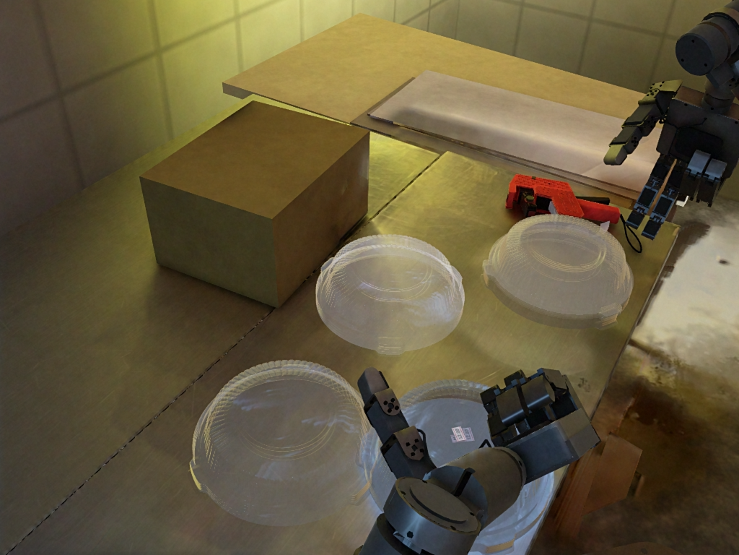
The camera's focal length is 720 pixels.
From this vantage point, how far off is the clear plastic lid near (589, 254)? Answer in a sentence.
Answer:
It's roughly 1.184 meters from the lens.
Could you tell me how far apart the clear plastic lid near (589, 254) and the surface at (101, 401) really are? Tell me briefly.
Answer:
0.786 meters or so.
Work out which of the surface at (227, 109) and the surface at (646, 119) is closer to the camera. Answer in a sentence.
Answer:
The surface at (646, 119) is the nearer one.
